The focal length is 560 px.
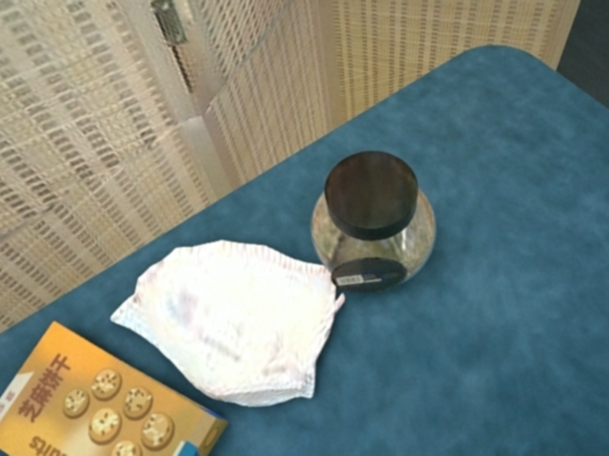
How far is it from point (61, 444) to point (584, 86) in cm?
152.6

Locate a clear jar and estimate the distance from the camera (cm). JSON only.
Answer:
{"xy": [388, 270], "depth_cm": 41.0}

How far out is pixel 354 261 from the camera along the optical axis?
393 millimetres

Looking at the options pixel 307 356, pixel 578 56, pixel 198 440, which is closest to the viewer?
pixel 198 440

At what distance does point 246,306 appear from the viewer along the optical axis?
432mm

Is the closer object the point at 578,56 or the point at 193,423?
the point at 193,423

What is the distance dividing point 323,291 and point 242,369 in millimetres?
87

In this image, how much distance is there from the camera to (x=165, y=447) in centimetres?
38.3

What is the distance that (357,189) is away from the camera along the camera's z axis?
1.280ft

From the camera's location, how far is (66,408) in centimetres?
40.6

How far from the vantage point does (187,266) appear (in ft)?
1.508

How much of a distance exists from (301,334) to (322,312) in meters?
0.026

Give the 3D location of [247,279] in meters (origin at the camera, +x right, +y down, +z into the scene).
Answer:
(-0.045, 0.041, 0.446)

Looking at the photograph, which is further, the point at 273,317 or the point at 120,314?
the point at 120,314

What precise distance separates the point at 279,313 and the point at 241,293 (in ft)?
0.118

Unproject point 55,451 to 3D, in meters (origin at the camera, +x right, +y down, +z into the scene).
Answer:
(-0.171, 0.154, 0.391)

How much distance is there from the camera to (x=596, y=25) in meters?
1.600

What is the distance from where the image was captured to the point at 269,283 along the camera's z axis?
444mm
